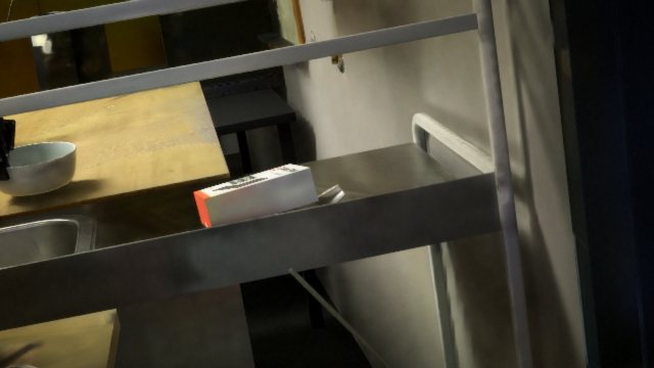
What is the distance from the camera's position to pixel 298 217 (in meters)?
1.608

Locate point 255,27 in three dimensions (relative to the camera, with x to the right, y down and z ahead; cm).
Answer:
(-25.0, -55.2, 394.0)

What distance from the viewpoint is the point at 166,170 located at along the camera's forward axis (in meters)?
2.248

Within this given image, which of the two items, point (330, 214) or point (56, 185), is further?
point (56, 185)

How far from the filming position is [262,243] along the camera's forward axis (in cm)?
160.8

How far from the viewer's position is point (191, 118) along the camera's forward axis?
108.82 inches

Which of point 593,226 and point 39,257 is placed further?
point 39,257

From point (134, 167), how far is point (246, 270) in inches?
30.70

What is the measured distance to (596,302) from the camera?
4.659 ft

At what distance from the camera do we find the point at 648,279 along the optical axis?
4.629ft

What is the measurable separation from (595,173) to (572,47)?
160 millimetres

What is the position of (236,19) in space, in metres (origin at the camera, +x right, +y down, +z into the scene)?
(-0.317, -0.575, 3.925)

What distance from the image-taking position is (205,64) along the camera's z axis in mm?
1527

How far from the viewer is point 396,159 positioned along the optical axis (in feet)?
6.760

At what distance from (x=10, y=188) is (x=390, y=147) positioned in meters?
0.730

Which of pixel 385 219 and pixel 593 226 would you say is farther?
pixel 385 219

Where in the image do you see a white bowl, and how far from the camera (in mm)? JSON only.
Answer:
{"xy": [54, 167], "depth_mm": 2134}

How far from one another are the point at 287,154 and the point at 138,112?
28.41 inches
